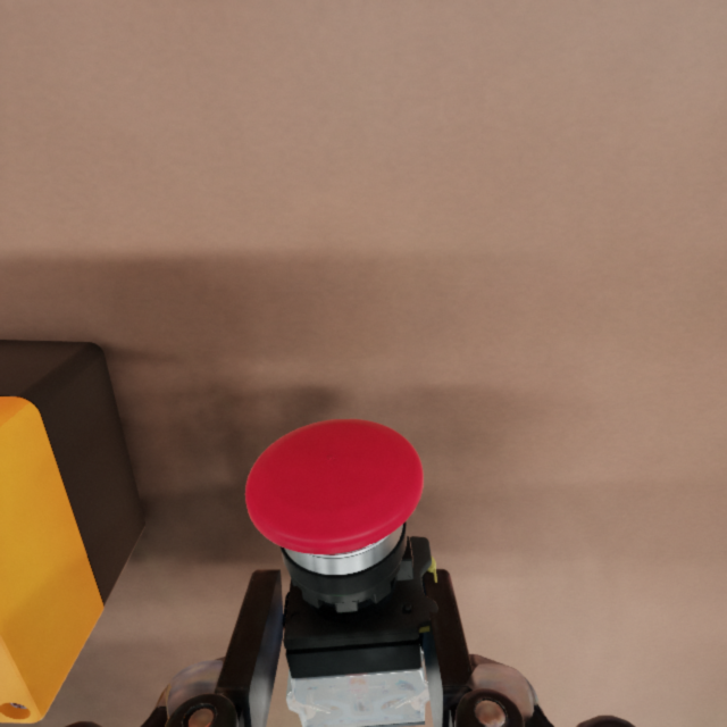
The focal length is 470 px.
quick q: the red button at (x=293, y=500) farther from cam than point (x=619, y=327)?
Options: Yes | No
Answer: No
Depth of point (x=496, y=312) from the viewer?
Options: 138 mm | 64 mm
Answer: 138 mm
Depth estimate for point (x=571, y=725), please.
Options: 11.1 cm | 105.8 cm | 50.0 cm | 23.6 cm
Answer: 23.6 cm
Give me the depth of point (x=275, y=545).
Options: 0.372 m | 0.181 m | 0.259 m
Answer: 0.181 m
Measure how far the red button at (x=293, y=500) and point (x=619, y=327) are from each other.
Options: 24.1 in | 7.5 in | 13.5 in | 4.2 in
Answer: 4.2 in
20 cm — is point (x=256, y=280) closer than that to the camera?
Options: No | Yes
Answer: Yes
